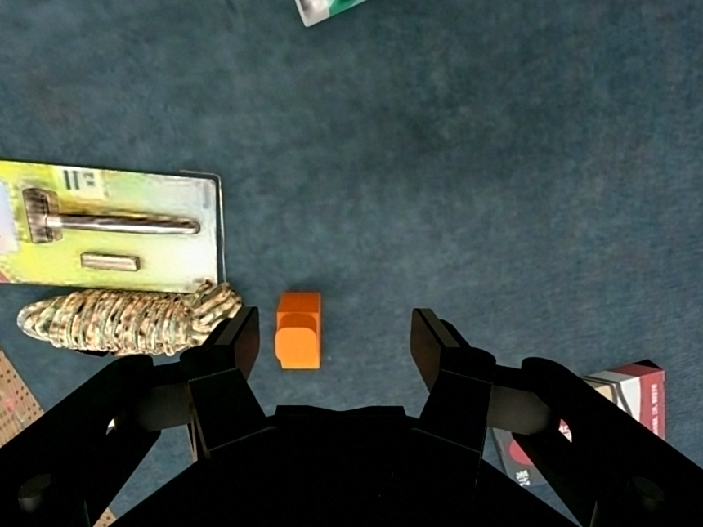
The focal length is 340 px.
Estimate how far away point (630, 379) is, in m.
0.30
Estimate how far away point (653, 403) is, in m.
0.30
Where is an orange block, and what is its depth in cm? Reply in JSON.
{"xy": [299, 339], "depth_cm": 23.3}
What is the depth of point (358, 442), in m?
0.07
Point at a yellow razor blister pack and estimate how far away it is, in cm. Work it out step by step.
Location: (141, 239)
Edge pixels: (79, 286), (86, 168)
Size in the image = sqrt((86 - 79)^2 + (286 - 168)^2) = 118 px
Real size: about 9.5 cm
Distance = focal length * real size / size in the image = 340 * 9.5 / 118 = 27.4 cm
